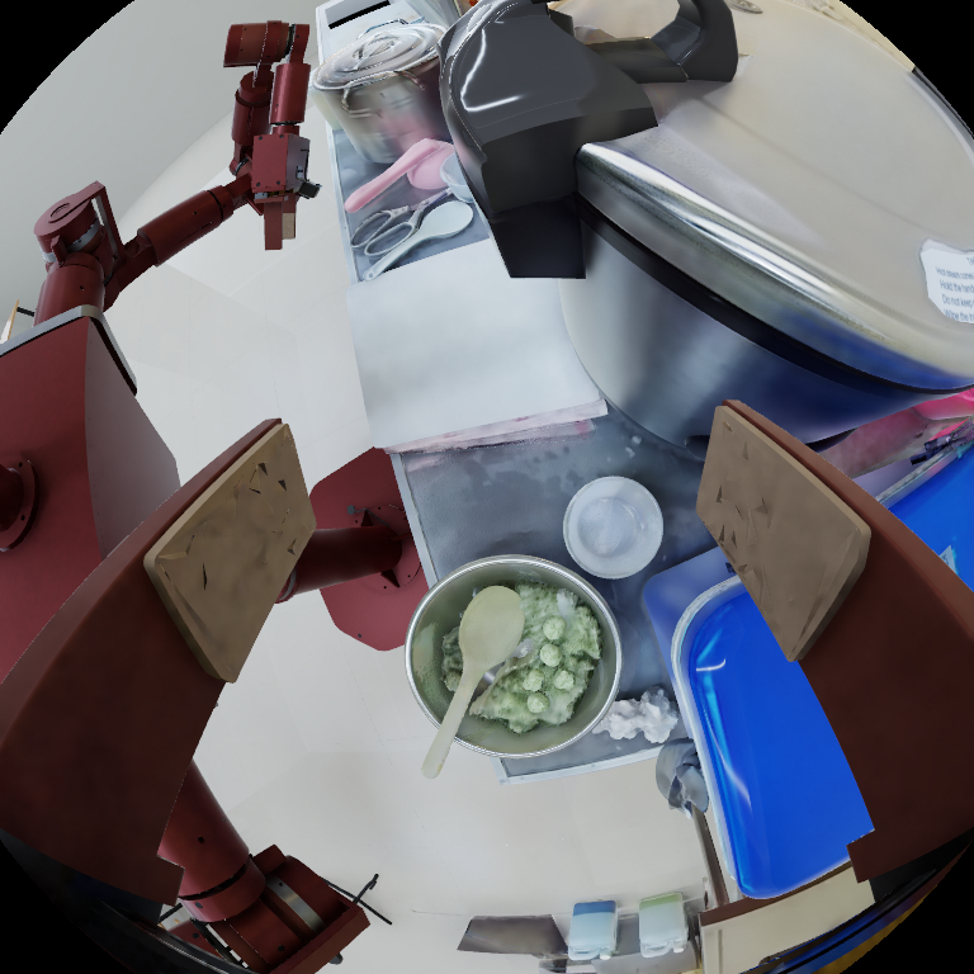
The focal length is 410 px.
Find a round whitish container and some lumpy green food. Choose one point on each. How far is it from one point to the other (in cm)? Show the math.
Round whitish container: at (627, 520), depth ≈ 44.0 cm
Lumpy green food: at (501, 704), depth ≈ 40.4 cm
Gap in the image plane ≈ 24.1 cm
Depth gap = 44.0 − 40.4 = 3.6 cm
Distance = √(gap in the image plane² + depth gap²) = √(24.1² + 3.6²) = 24.4 cm
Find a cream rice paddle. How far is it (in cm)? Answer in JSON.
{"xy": [492, 620], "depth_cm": 41.6}
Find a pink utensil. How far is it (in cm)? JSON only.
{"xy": [419, 162], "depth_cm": 48.2}
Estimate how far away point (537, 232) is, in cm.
18.6
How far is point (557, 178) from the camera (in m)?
0.149
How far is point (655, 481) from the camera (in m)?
0.439
